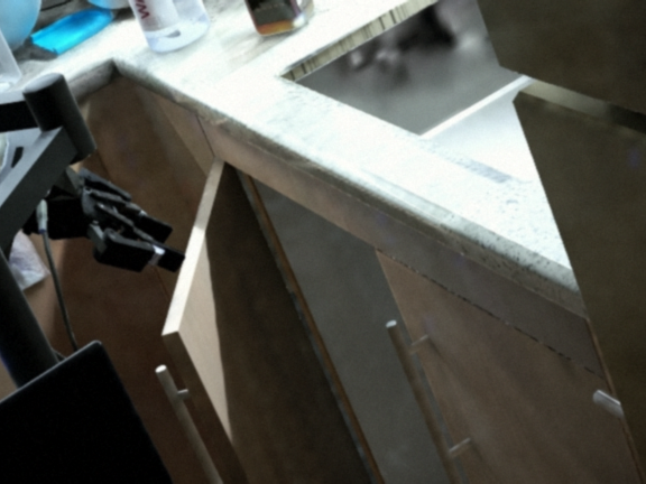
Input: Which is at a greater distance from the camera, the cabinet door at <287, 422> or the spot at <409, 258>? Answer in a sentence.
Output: For the cabinet door at <287, 422> versus the spot at <409, 258>, the deeper object is the cabinet door at <287, 422>.
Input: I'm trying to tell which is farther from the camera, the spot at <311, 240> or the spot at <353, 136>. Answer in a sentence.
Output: Comparing the spot at <311, 240> with the spot at <353, 136>, the object at greater depth is the spot at <311, 240>.
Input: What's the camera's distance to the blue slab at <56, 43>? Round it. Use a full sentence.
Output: The distance from the camera to the blue slab at <56, 43> comes out to 231 cm.
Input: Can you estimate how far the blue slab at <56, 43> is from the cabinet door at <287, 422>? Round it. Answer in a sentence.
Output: distance from the cabinet door at <287, 422> to the blue slab at <56, 43> is roughly 63 cm
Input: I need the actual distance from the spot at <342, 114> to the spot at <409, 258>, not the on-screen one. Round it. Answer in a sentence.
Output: The direct distance between the spot at <342, 114> and the spot at <409, 258> works out to 18 cm.
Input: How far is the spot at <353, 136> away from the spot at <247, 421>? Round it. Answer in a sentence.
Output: The spot at <353, 136> and the spot at <247, 421> sit about 35 cm from each other.
